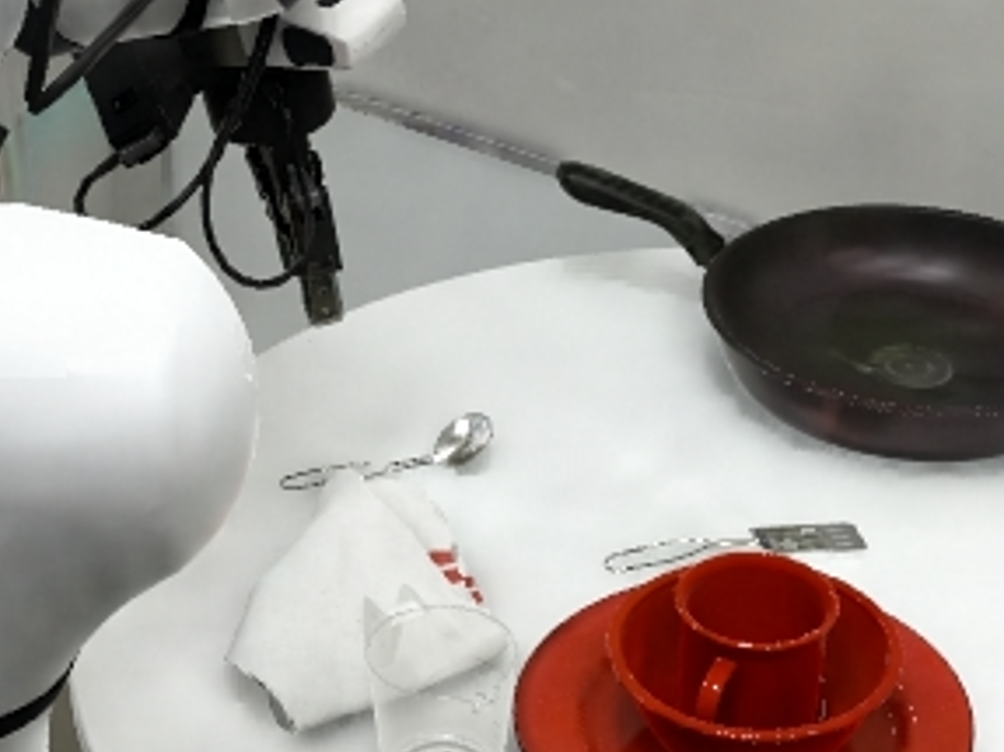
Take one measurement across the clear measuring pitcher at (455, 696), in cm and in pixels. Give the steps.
Actual span ≈ 7.5 cm
Opposite edges: (371, 696), (510, 696)
Apparent span = 510 - 371 = 139 px
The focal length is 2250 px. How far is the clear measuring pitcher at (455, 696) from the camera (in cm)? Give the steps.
Distance = focal length · actual span / apparent span = 2250 · 7.5 / 139 = 121.4 cm
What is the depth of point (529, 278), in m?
1.753
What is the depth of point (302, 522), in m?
1.464
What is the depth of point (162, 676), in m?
1.326
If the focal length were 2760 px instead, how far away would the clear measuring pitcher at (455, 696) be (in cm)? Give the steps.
Distance = focal length · actual span / apparent span = 2760 · 7.5 / 139 = 148.9 cm
